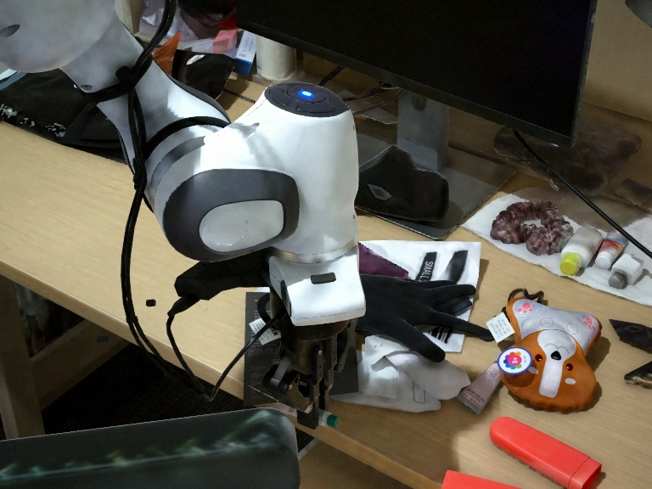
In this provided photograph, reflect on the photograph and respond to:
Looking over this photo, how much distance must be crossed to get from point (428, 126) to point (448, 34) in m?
0.210

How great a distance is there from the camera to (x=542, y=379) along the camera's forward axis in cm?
120.2

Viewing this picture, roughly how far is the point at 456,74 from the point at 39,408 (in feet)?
3.432

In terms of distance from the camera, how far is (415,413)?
121.2 cm

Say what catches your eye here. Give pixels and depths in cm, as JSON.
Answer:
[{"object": "black pouch", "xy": [393, 168], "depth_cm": 148.9}, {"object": "black glove", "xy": [391, 316], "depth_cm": 127.8}, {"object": "small tube", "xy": [489, 379], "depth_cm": 123.3}]

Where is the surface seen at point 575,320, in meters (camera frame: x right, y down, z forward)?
(0.272, 0.083, 1.248)

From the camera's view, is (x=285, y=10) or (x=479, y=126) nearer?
(x=285, y=10)

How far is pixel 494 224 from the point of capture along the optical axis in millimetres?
1471

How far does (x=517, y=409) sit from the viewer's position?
1.216 m

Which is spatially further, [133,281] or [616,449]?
[133,281]

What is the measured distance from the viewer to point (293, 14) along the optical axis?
5.019 ft

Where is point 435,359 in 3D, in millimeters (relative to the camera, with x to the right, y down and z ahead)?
(119, 125, 1237)

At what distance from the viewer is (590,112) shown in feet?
5.627

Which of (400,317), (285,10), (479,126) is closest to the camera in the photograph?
(400,317)

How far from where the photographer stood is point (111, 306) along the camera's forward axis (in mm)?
1363

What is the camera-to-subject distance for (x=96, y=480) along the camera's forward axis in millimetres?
435

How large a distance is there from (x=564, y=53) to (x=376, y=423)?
1.520ft

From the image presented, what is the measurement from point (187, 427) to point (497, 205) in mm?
1119
